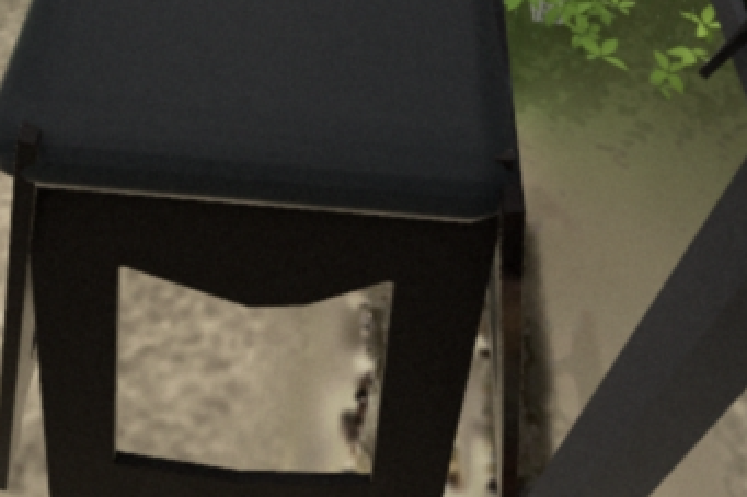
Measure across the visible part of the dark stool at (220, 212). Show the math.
Real span ≈ 30.0 cm
Edge pixels: (11, 209), (525, 218)
Apparent span = sqrt((525 - 11)^2 + (218 - 209)^2) = 514 px
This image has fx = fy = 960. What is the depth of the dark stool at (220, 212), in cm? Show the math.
Distance = focal length * real span / apparent span = 960 * 30.0 / 514 = 56.0 cm
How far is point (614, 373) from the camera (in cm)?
53.2
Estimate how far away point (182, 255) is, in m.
0.601
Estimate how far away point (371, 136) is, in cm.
55.2
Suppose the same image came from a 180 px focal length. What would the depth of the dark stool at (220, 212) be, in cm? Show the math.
Distance = focal length * real span / apparent span = 180 * 30.0 / 514 = 10.5 cm
